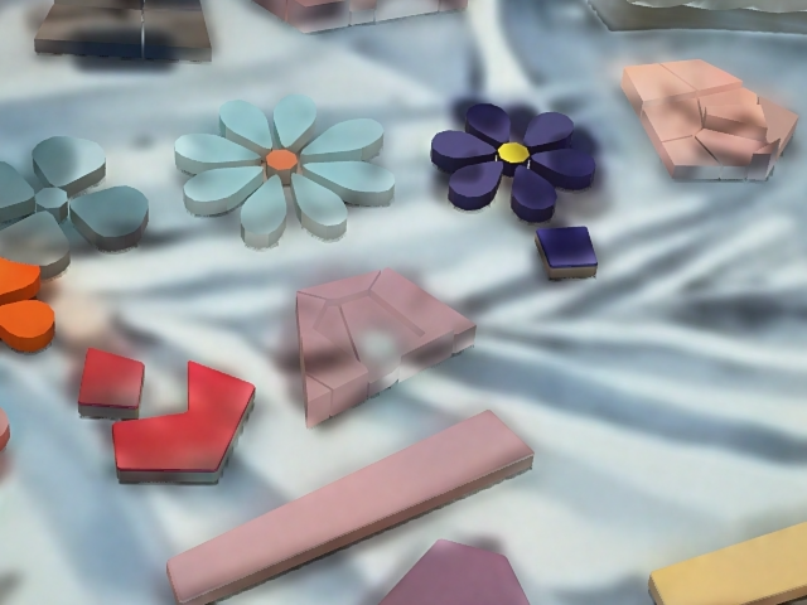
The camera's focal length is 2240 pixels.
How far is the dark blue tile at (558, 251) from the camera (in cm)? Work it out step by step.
Physical size ~ 1.0 cm
Edge pixels: (539, 253), (593, 250)
Size in pixels = sqrt((593 - 539)**2 + (253 - 250)**2) = 54 px
Distance from the camera = focal length * physical size / size in pixels = 2240 * 1.0 / 54 = 41.5 cm
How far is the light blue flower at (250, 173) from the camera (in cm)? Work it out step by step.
Physical size ~ 3.8 cm
Edge pixels: (186, 182), (368, 158)
Size in pixels = sqrt((368 - 186)**2 + (182 - 158)**2) = 184 px
Distance from the camera = focal length * physical size / size in pixels = 2240 * 3.8 / 184 = 46.3 cm
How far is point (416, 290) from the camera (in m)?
0.417
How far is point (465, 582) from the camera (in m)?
0.370
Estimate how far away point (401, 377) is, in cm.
40.6
